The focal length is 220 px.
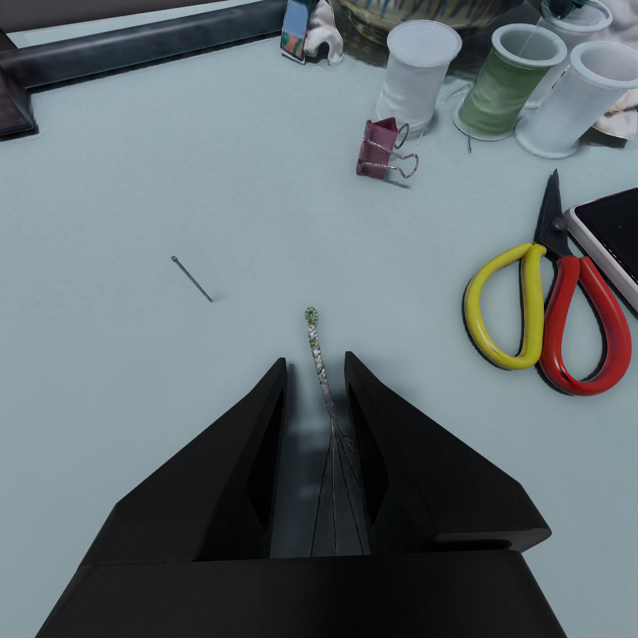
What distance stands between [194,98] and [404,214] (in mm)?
213

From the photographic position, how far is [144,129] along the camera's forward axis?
0.186m

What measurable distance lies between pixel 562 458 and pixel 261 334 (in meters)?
0.172

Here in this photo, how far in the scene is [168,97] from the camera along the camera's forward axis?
198 mm

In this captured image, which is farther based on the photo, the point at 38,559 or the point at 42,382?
the point at 42,382

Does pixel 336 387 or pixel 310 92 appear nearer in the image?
pixel 336 387

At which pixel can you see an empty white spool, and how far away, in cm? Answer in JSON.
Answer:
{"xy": [579, 94], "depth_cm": 14.8}

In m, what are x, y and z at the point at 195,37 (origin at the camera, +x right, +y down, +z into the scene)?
(-0.115, -0.261, 0.207)

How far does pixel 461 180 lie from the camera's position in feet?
0.559

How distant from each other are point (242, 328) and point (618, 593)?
215 millimetres

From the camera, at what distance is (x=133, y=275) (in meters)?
0.145

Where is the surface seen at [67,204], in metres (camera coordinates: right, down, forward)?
(-0.182, -0.083, 0.162)

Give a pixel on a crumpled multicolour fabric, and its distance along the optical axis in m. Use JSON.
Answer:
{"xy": [293, 47], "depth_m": 0.210}

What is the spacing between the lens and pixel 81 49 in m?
0.190

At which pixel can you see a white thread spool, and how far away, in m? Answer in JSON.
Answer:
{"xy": [412, 104], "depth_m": 0.163}

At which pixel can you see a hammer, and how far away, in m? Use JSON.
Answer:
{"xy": [34, 70], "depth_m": 0.188}

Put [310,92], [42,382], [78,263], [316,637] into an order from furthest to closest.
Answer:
1. [310,92]
2. [78,263]
3. [42,382]
4. [316,637]

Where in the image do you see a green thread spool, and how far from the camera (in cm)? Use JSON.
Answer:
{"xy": [514, 78], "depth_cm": 15.1}

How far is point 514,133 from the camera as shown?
7.33 inches

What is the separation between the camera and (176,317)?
0.447 feet

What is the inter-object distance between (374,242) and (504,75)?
0.472 ft

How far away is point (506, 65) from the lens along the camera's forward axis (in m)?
0.148
